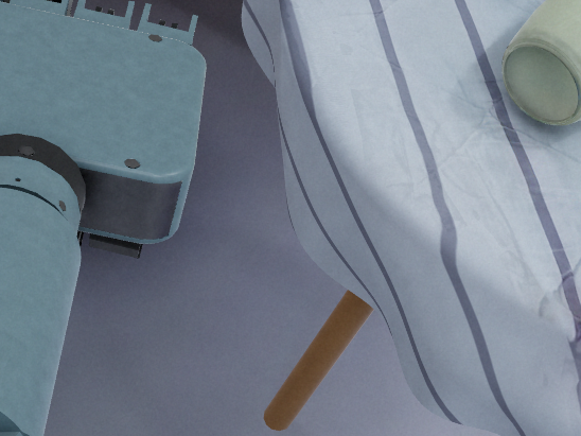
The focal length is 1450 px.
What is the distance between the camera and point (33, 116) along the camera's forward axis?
476mm

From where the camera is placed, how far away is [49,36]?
51.8 cm

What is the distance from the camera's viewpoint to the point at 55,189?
0.44 m

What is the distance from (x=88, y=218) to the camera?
1.567 ft

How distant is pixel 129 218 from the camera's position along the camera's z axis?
0.48m

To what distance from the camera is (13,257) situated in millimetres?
405

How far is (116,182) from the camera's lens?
18.46 inches

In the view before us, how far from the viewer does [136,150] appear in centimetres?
47.5

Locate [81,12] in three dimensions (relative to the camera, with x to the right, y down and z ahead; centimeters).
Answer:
(-7.9, -7.7, 54.0)

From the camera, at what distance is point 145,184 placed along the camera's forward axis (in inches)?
18.47
